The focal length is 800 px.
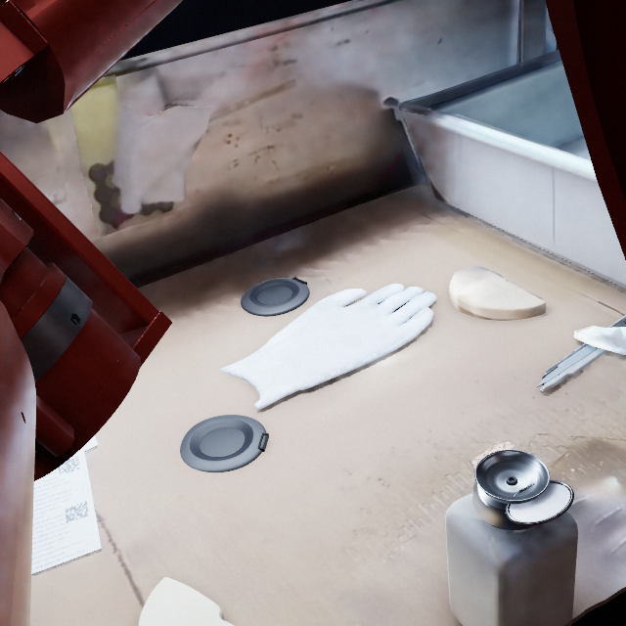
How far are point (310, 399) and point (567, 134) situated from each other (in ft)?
1.830

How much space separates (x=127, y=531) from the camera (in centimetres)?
54.0

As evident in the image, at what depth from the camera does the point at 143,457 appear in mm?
601

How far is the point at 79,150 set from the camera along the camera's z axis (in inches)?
28.33

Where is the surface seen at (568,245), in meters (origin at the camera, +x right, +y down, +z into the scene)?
(0.238, -0.063, 0.747)

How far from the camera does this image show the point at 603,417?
0.582 m

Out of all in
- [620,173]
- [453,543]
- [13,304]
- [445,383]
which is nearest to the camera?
[620,173]

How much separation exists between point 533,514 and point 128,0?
28.0cm

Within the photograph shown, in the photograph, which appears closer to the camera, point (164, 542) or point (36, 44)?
point (36, 44)

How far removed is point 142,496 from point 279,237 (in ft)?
1.316

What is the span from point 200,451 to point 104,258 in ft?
1.069

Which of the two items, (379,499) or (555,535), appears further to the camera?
(379,499)

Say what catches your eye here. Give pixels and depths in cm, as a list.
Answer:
- dark round disc (205, 445): 60.5 cm
- dispenser bottle (491, 525): 39.3 cm
- white cotton glove (283, 361): 67.4 cm

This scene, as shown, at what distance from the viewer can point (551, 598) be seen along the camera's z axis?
41.1 cm

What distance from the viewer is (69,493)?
57.9 centimetres

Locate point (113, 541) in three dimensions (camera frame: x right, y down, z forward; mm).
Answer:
(-133, 152, 535)

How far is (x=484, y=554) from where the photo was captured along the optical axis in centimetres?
38.8

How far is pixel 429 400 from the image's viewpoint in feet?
2.050
